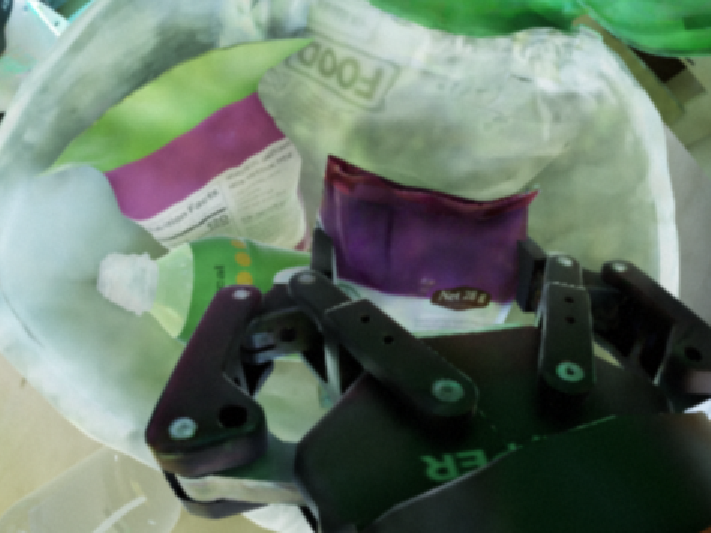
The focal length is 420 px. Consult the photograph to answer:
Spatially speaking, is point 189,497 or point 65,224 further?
point 65,224

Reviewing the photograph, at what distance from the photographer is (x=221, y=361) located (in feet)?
0.29

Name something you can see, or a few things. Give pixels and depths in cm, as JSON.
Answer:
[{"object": "food pouch", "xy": [177, 159], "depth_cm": 16.6}]

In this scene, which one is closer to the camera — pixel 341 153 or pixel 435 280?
pixel 435 280

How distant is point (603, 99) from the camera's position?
0.443 ft

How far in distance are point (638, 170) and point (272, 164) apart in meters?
0.16

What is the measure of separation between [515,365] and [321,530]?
0.05m

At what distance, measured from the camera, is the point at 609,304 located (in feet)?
0.40

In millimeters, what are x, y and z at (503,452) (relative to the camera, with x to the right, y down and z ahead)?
(26, 33, 67)

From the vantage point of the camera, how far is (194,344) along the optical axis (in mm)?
93

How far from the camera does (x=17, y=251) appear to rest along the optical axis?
129mm

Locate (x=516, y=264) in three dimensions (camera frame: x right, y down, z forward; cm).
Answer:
(5.7, 0.0, 14.2)

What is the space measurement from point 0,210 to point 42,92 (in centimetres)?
4.8

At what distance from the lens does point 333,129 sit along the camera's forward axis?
0.17 m

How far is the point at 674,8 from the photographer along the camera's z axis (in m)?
0.10

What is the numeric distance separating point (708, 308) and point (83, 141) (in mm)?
592

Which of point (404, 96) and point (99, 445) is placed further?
point (99, 445)

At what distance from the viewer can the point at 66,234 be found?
0.14 m
